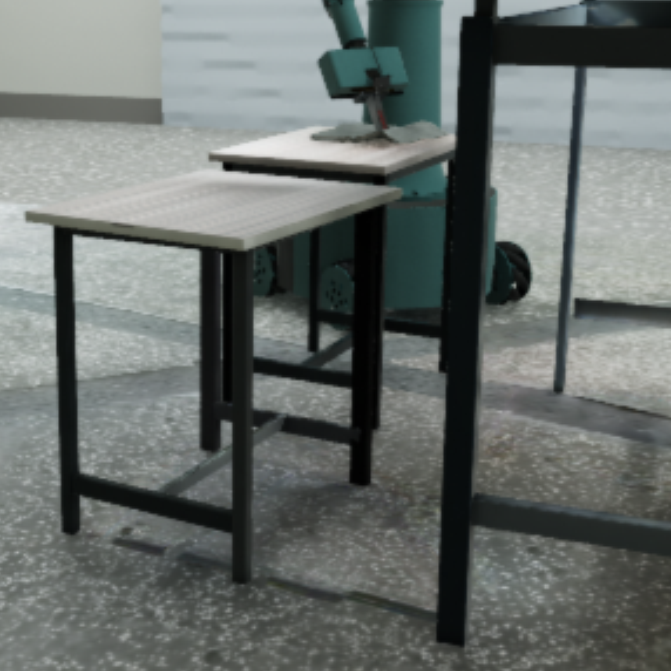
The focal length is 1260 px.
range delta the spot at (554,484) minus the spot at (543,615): 1.2 ft
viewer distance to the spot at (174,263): 10.3 ft
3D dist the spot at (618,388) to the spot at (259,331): 2.4 ft
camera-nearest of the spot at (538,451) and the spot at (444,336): the spot at (538,451)
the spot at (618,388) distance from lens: 7.5 ft
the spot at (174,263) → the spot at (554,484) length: 5.0 ft
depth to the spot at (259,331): 8.5 ft
